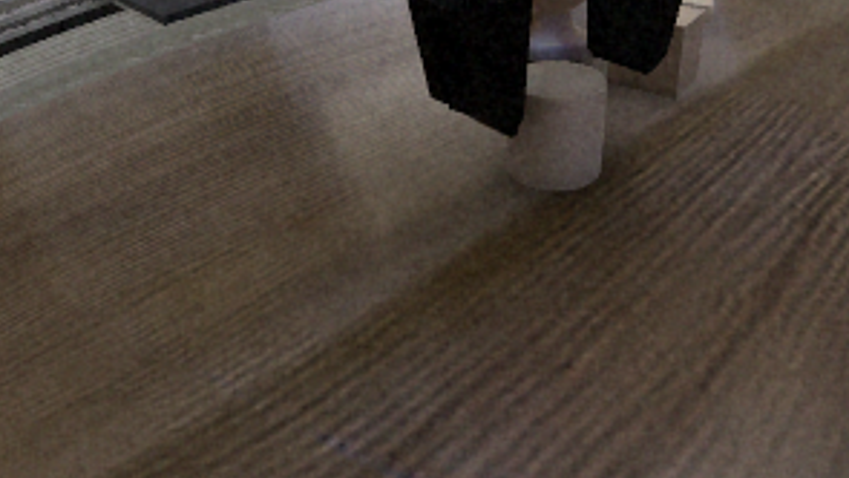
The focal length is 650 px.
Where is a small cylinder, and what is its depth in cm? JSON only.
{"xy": [577, 131], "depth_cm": 17.8}
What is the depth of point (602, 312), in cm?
14.6
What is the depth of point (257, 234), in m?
0.171
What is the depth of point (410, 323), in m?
0.143
